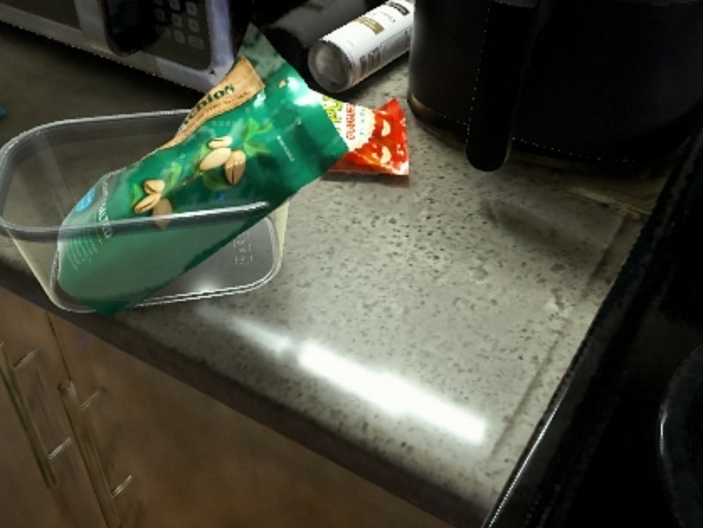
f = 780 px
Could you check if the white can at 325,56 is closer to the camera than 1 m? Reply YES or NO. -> YES
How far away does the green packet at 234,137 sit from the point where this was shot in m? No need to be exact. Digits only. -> 0.49
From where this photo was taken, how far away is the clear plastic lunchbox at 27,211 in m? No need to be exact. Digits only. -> 0.54
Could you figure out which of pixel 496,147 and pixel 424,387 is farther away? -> pixel 496,147
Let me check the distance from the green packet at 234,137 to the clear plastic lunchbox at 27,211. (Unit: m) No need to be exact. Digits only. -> 0.16
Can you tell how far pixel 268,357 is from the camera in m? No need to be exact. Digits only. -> 0.50
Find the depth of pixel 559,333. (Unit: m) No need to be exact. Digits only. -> 0.51
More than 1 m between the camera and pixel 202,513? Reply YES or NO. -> NO
